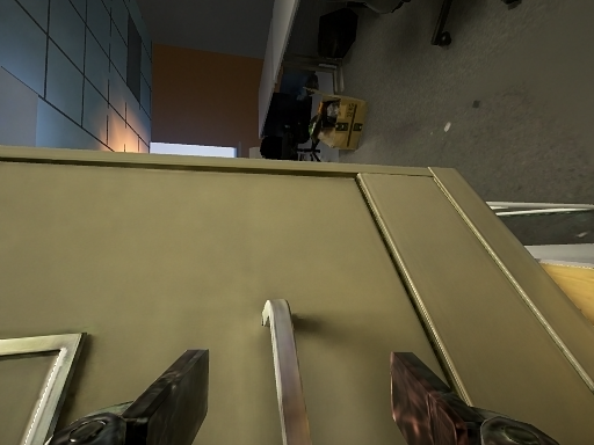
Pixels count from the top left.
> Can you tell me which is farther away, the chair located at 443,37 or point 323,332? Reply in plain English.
It would be the chair located at 443,37.
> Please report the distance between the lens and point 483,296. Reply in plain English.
Its depth is about 18.4 centimeters.
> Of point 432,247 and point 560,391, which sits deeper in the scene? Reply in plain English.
I'd go with point 432,247.
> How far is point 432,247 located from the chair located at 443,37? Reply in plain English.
approx 170.9 centimeters
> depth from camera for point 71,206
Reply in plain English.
17.6 centimeters, roughly.
